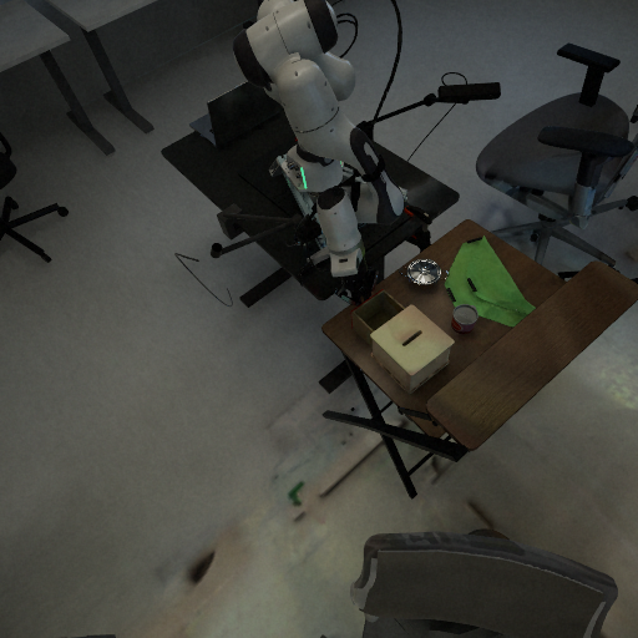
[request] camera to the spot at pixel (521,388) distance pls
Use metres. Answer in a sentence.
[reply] The camera is 1.05 m from the spot at pixel (521,388).
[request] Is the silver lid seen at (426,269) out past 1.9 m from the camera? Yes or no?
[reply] no
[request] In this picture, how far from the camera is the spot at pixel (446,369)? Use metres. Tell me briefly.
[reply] Close to 1.24 m.
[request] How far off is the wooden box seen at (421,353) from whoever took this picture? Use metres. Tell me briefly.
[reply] Maybe 1.15 m.
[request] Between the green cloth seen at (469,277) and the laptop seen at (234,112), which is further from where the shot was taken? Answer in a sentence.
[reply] The laptop, it's more distant.
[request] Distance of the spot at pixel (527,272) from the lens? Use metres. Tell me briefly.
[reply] Around 1.39 m.
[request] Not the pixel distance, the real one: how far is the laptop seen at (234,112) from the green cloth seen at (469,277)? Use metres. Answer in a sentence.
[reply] The distance is about 1.04 m.
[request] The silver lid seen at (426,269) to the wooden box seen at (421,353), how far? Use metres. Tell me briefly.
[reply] Somewhere around 0.32 m.
